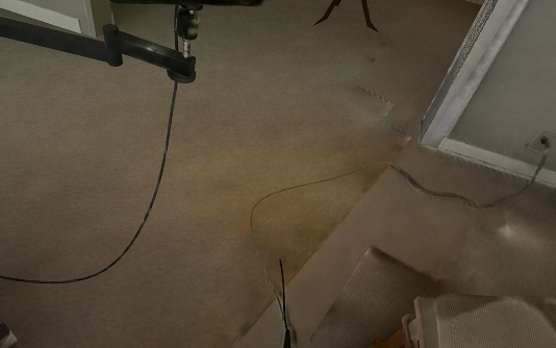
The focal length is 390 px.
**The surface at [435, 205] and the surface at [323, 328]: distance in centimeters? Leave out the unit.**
87

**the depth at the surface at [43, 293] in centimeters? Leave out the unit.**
125

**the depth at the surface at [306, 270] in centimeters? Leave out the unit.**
148

